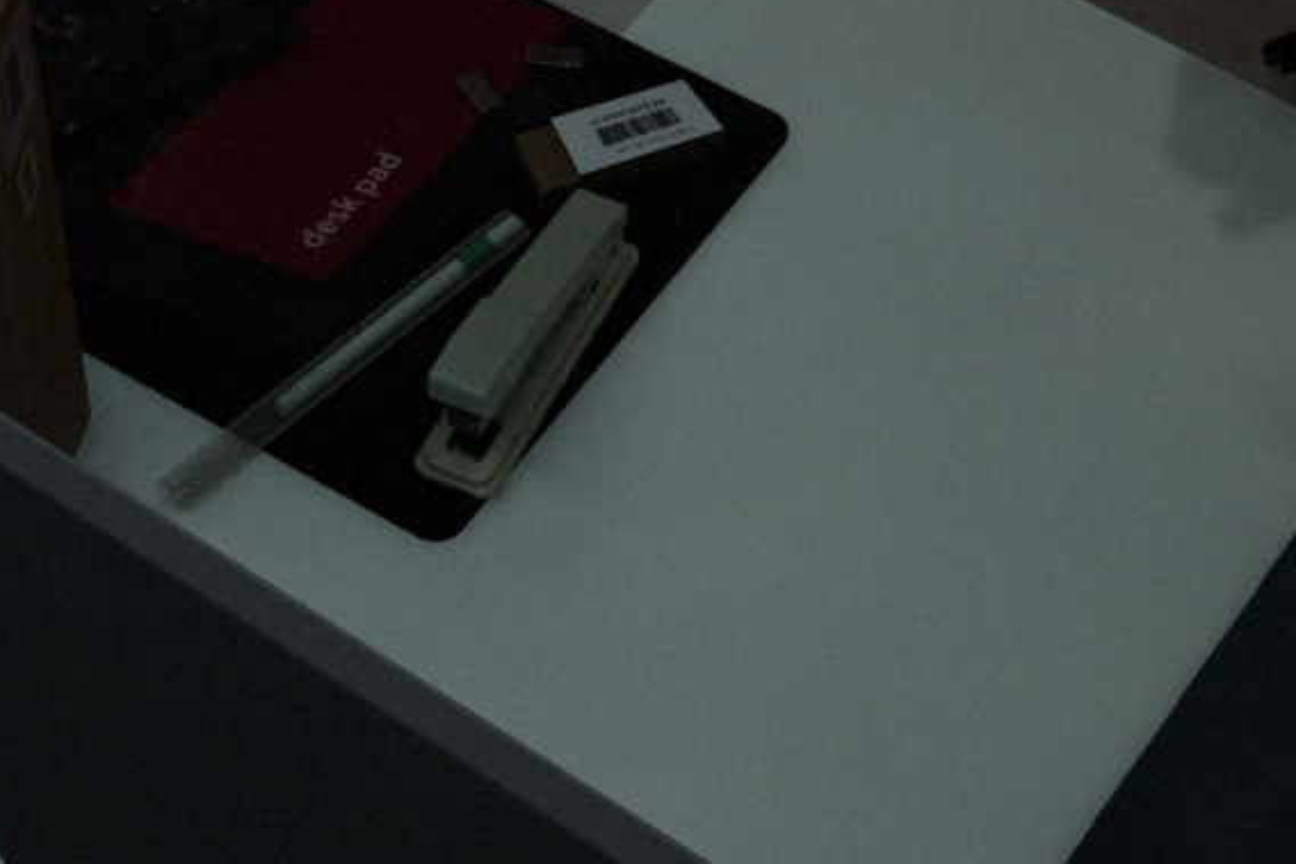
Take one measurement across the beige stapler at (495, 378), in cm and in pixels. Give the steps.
True size ≈ 15.4 cm
Endpoints: (433, 480), (607, 198)
Size in pixels = √((607 - 433)² + (480 - 198)²) = 331 px
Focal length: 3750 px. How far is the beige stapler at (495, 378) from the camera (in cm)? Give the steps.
Depth = focal length × true size / size in pixels = 3750 × 15.4 / 331 = 174.5 cm
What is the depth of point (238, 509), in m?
1.620
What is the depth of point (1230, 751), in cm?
153.1
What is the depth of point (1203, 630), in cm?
158.0
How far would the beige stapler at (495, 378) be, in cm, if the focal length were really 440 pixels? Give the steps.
Depth = focal length × true size / size in pixels = 440 × 15.4 / 331 = 20.5 cm
